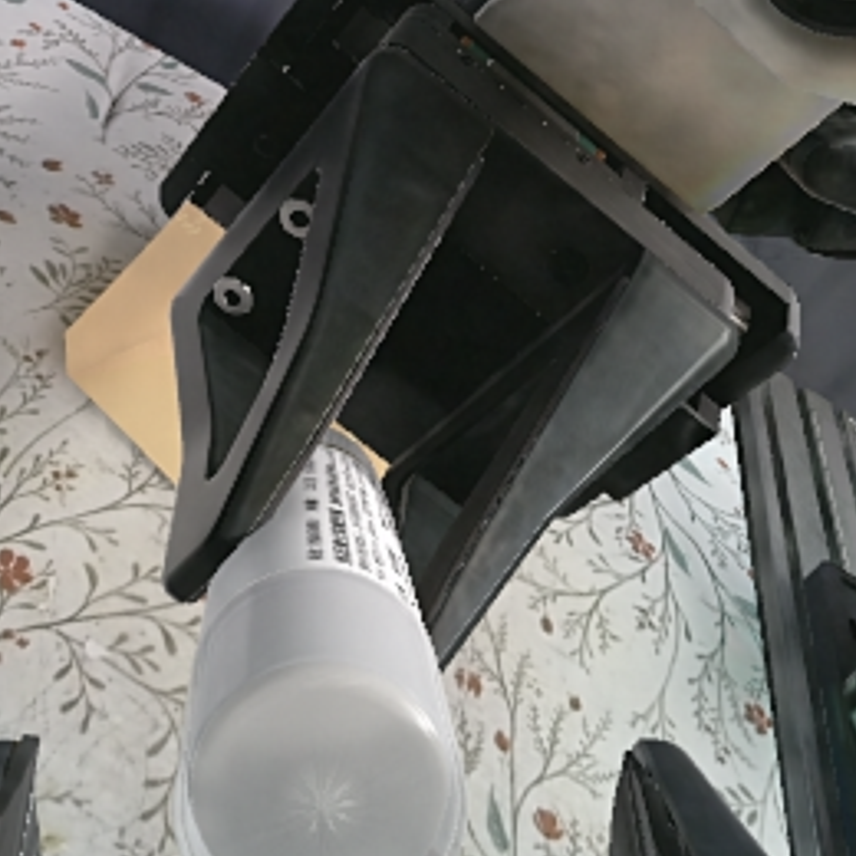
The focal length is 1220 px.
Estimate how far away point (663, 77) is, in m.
0.19
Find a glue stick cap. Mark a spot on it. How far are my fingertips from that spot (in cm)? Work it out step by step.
Where the fingertips would meet: pixel (325, 806), depth ~ 9.9 cm
Glue stick cap: pixel (357, 804), depth ~ 10.3 cm
Forward = object depth - fingertip depth = 10.3 - 9.9 = 0.4 cm
Right of the fingertips ~ 0.3 cm
Down from the fingertips ~ 0.2 cm
Distance = sqrt(forward**2 + right**2 + down**2) = sqrt(0.4**2 + 0.3**2 + 0.2**2) = 0.5 cm
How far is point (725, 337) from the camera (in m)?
0.18
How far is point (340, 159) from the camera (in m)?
0.17
